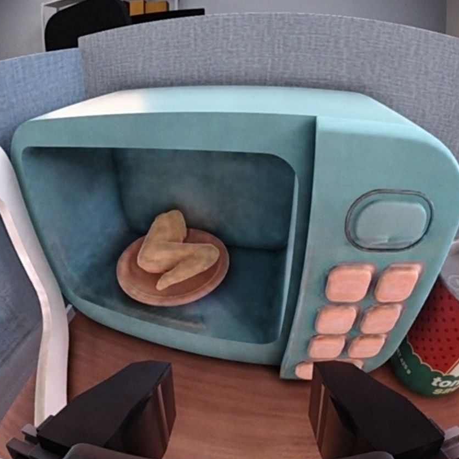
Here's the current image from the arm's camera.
[request] How far away from the fingertips is the spot at pixel (411, 247), in centimetres? Answer in JSON.
[reply] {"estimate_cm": 7.8}
[request] Along the gripper's pointing direction, how far is the fingertip plane from the spot at pixel (338, 109), in centimetres? Answer in JSON.
[reply] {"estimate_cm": 1.9}
[request] What translation, sideways and vertical only, points the jaws at the chicken wing, in centimetres? Answer in JSON. Use signs: + is right and down.
[reply] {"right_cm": -3.5, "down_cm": -2.8}
